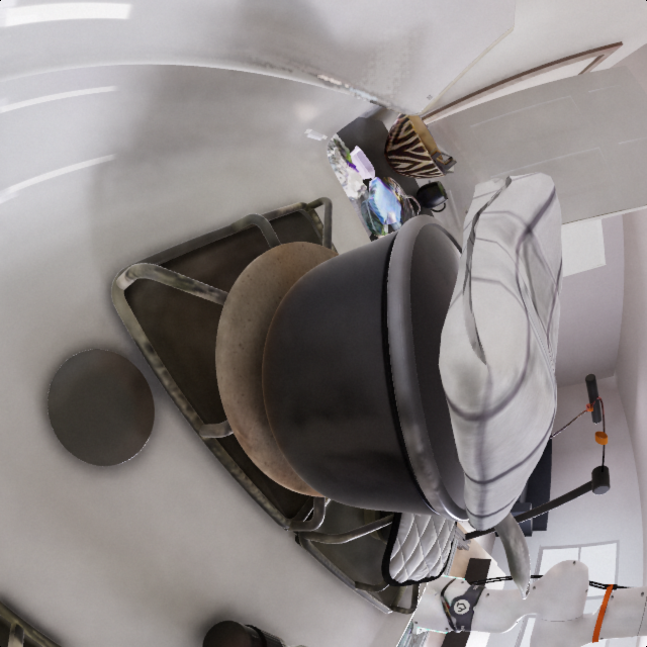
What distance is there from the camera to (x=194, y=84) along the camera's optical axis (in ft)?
0.450

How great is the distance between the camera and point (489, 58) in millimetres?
717

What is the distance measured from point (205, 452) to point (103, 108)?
20.8 cm

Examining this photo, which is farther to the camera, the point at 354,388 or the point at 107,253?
the point at 107,253

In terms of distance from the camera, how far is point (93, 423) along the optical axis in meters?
0.125

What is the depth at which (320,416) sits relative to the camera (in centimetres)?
12.4

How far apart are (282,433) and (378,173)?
95.5cm

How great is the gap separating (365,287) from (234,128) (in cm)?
19.3

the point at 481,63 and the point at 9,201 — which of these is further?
the point at 481,63

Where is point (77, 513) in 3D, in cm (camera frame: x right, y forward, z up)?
(-13.1, 10.9, -10.1)

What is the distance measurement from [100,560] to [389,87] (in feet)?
1.109

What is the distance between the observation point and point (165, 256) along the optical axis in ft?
0.584

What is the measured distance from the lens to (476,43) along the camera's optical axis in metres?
0.165

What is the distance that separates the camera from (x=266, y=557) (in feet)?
0.606

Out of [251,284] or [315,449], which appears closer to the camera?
[315,449]

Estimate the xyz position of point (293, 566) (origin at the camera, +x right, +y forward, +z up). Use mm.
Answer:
(-24, 198, -194)

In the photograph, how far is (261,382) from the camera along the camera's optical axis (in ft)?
0.542
